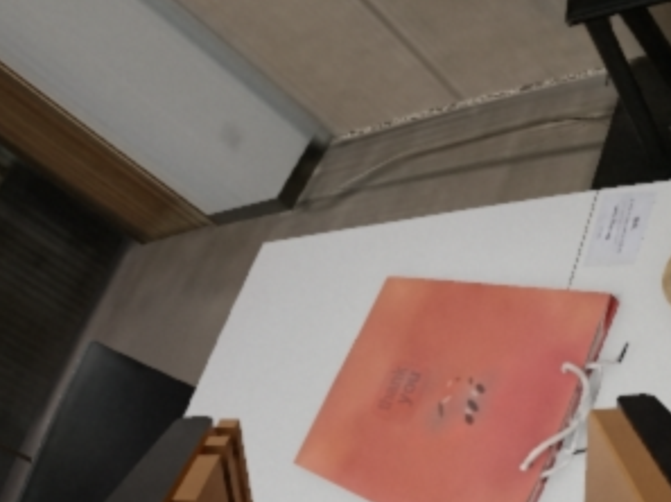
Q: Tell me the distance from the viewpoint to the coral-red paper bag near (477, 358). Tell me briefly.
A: 822 mm or so.
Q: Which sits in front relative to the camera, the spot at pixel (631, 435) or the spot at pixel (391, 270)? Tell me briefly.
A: The spot at pixel (631, 435).
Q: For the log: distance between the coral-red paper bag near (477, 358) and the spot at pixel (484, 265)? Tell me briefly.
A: It's about 156 mm.
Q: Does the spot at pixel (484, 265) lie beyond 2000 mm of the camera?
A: No
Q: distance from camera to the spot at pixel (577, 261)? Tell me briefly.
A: I'd say 817 mm.
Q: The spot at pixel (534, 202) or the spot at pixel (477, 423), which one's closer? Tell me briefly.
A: That's the spot at pixel (477, 423).
